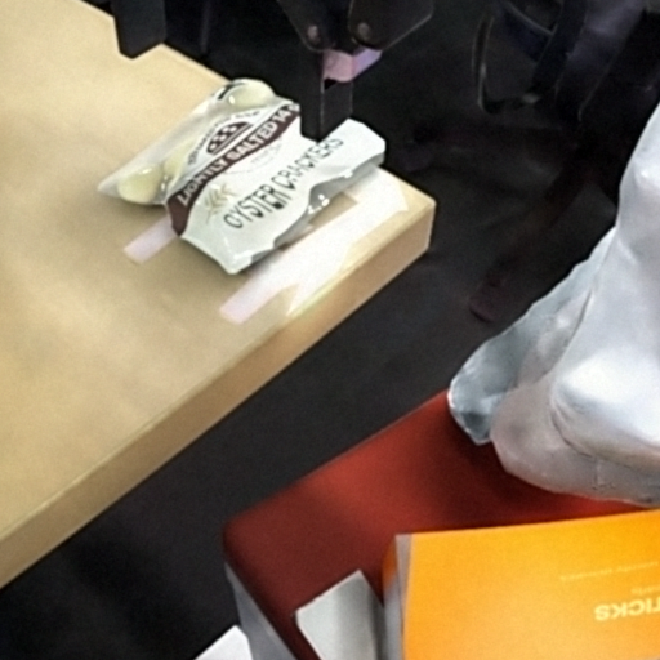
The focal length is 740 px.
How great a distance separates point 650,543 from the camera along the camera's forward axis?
0.35m

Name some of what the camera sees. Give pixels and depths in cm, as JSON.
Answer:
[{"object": "oyster cracker packet", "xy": [248, 173], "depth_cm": 27.5}]

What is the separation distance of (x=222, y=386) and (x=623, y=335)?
23.2 centimetres

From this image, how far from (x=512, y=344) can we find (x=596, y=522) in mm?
138

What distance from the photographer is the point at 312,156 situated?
0.950 feet

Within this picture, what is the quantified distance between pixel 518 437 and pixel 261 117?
0.754ft

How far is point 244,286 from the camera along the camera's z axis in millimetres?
264

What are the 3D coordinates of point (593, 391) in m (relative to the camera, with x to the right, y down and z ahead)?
(0.136, 0.034, 0.365)

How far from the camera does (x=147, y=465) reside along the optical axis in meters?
0.24

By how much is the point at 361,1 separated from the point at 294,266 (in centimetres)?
11.0

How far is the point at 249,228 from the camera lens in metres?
0.27

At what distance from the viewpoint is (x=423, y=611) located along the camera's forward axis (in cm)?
32.9

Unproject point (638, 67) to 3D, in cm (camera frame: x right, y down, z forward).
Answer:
(39.7, -32.1, 83.9)

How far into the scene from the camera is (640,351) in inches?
14.55

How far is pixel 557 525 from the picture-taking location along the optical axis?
1.172 feet
